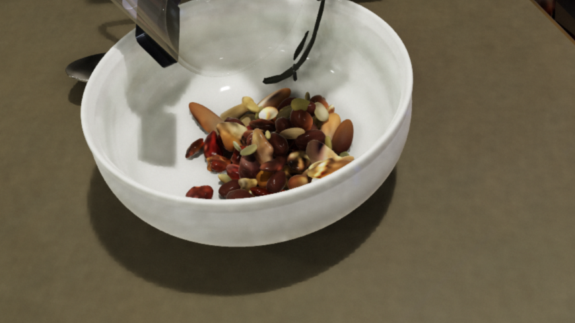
Q1. What's the range from the camera to the raisin at x=271, y=164?
A1. In camera coordinates, the raisin at x=271, y=164 has a depth of 40.7 centimetres.

Q2. What's the camera depth reading for the spot at pixel x=560, y=128?
A2. The spot at pixel x=560, y=128 lies at roughly 44.3 centimetres from the camera.

Q3. how far away is the spot at pixel x=380, y=322 from the camera in this shot
A3. The spot at pixel x=380, y=322 appears at a camera distance of 36.7 centimetres.

Q4. The spot at pixel x=69, y=199 is how far from the camera?
A4. The range from the camera to the spot at pixel x=69, y=199 is 44.6 centimetres.

Q5. How far off is the raisin at x=271, y=164 from the spot at pixel x=380, y=322?
A5. The real-world distance between the spot at pixel x=380, y=322 and the raisin at x=271, y=164 is approximately 9.7 centimetres.

Q6. depth from camera for the almond at x=345, y=137
A6. Looking through the camera, the almond at x=345, y=137 is about 42.1 centimetres away.

Q7. Estimate the distance between the camera and the spot at pixel x=156, y=105.
A7. The spot at pixel x=156, y=105 sits 44.9 centimetres from the camera.

